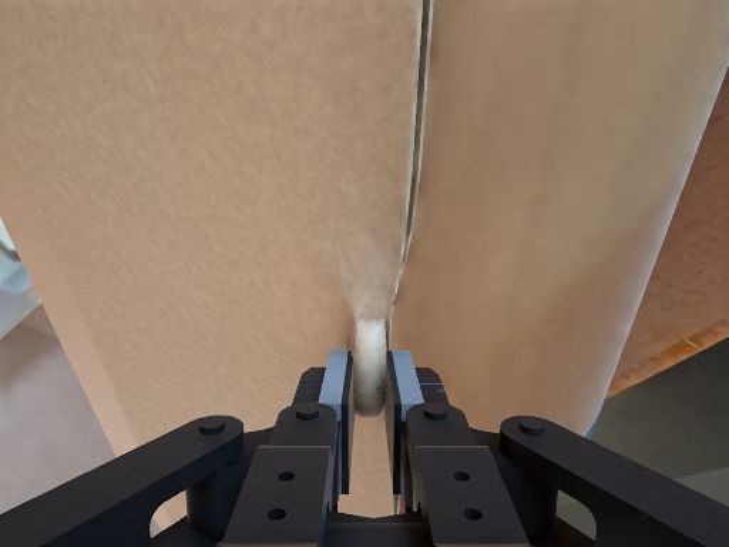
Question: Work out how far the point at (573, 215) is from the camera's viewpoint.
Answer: 209 millimeters

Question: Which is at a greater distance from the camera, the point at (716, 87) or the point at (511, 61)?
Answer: the point at (716, 87)

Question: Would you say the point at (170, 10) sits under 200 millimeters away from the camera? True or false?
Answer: true

